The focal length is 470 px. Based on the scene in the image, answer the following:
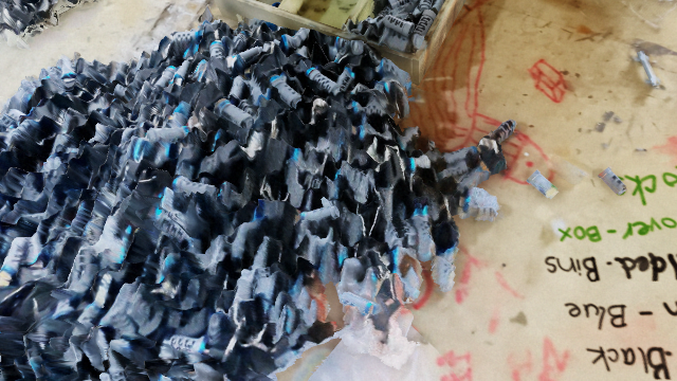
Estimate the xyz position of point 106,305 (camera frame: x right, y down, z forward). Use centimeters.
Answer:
(-18.7, 9.3, 38.3)

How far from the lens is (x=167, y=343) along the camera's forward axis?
0.370 meters

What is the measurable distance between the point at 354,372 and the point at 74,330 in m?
0.227

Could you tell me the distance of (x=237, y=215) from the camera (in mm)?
386

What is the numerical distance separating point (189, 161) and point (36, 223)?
0.169 metres

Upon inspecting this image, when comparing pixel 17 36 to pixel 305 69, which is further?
pixel 17 36

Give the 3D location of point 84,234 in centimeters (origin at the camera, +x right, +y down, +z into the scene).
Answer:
(-22.1, 3.8, 41.2)

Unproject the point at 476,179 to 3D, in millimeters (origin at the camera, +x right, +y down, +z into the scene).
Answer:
(120, -10, 412)

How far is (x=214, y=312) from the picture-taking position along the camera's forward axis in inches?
14.95

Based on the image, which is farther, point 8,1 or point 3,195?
point 8,1

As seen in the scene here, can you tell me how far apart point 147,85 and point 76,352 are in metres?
0.243

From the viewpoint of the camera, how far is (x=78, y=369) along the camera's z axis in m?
0.373

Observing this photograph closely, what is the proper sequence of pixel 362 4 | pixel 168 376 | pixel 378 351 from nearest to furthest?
pixel 168 376 → pixel 378 351 → pixel 362 4

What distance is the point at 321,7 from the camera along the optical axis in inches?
20.49

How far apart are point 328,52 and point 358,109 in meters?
0.099

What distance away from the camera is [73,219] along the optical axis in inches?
16.41

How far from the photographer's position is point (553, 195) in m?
0.401

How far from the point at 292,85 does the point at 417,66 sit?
0.399 feet

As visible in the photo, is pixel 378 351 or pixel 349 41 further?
pixel 349 41

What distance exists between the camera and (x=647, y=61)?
0.439 meters

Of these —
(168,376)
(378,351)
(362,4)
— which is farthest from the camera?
(362,4)

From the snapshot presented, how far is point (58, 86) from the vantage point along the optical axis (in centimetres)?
48.9

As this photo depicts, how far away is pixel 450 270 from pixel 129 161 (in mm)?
270
